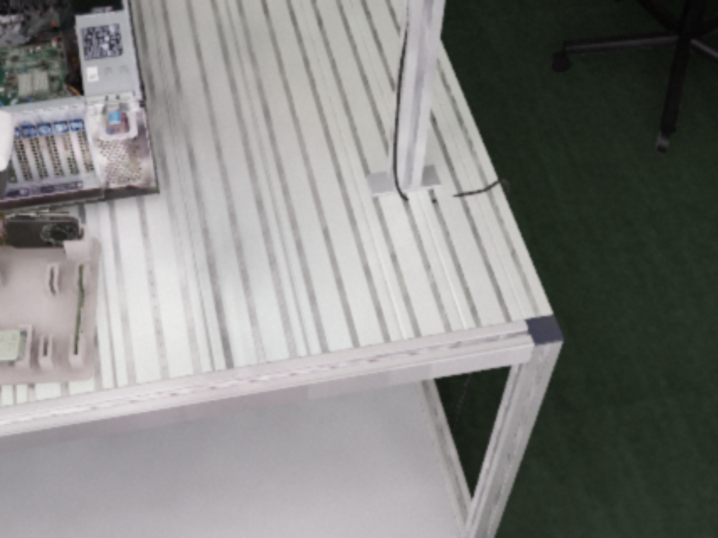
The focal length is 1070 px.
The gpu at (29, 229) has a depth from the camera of 1.35 meters.
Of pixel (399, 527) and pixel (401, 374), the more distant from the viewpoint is pixel (399, 527).
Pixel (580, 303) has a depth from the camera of 2.44 meters.
